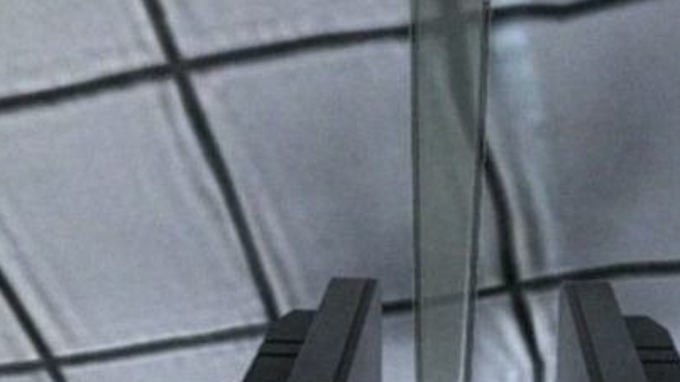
end effector tip to point 662,169 distance: 0.04 metres.
point 403,102 side-to-side offset from the jaws: Left 0.01 metres.
point 403,102 depth value: 0.15 metres.
